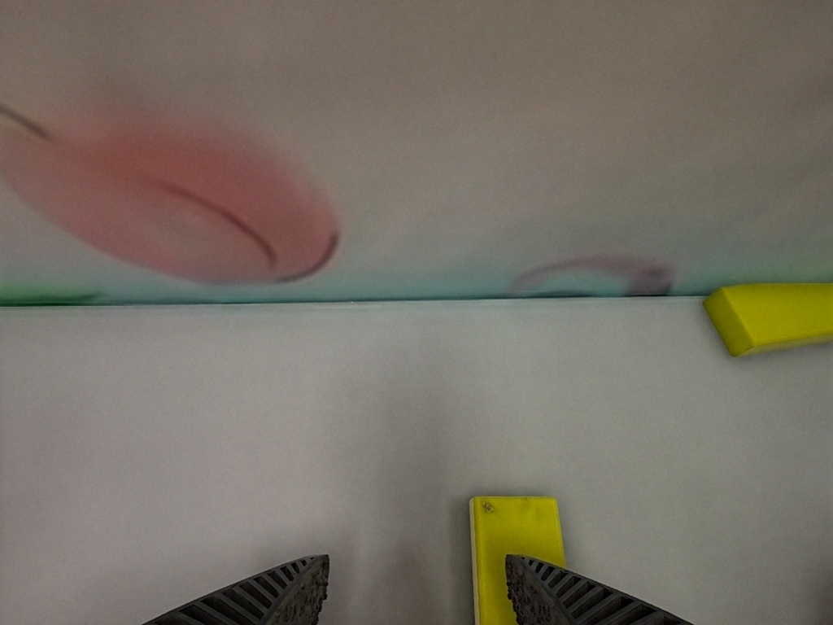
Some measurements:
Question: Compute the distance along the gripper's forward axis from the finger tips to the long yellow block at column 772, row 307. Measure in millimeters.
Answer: 64 millimeters

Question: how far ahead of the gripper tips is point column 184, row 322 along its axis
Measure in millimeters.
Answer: 78 millimeters

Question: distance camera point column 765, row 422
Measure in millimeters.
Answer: 178 millimeters

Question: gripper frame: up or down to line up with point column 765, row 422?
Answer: up

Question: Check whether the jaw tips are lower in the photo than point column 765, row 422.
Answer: yes

